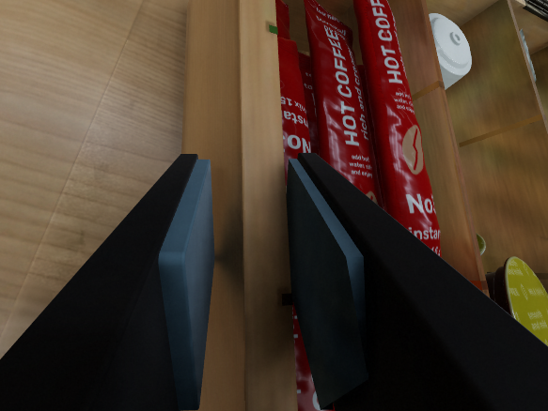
* **pixel x=180, y=29 distance from viewpoint:** 14.9 cm.
* **estimated depth of the red coffee sachet at x=397, y=126:** 9.9 cm.
* **depth of pixel x=399, y=205:** 9.3 cm.
* **depth at pixel x=30, y=230:** 10.2 cm.
* **pixel x=223, y=342 range from camera:** 6.9 cm.
